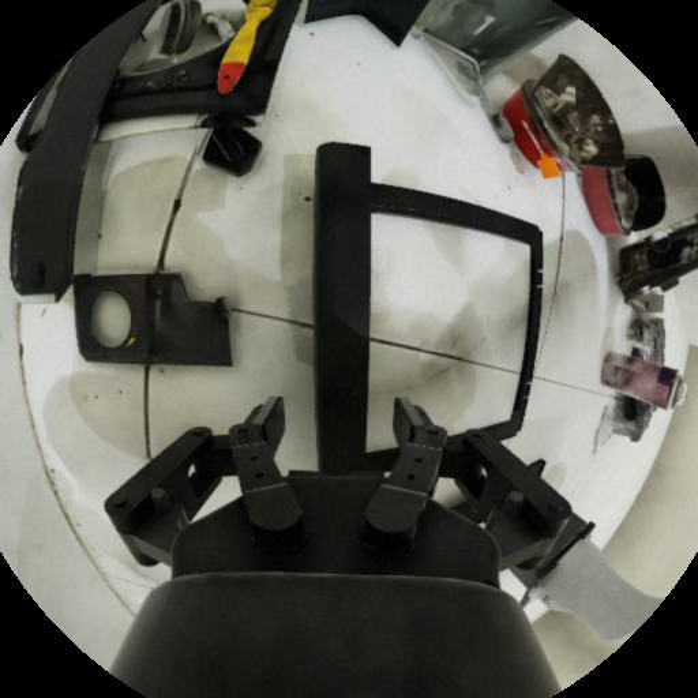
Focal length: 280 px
Query: Estimate the camera's range to the dark plate at (146, 296). Give it in m. No need to be exact. Number only.
Result: 0.16
Query: What's the distance to the long black panel at (47, 285) from the camera position? Give it in m. No need to be exact. Number only.
Result: 0.10
Query: How far away from the viewer does the mini stove at (556, 138) sit? Give it in m. No need to be exact. Number only.
Result: 0.18
Query: camera to the small black block at (225, 154) distance pls
Give it in m. No need to be exact. Number only.
Result: 0.15
Query: the camera and point (202, 526) less than 0.1 m apart?
Result: yes
Query: Measure the straight-line distance from the mini stove at (556, 138) to the dark plate at (146, 296). Give it in m. No need to be exact. Number only.
Result: 0.42
Query: Does point (319, 423) or point (325, 188) sit farther from the camera?
Result: point (319, 423)
Query: How much depth separates point (491, 442) from point (491, 218)? Give it in m. No need to be exact. Number only.
Result: 0.14
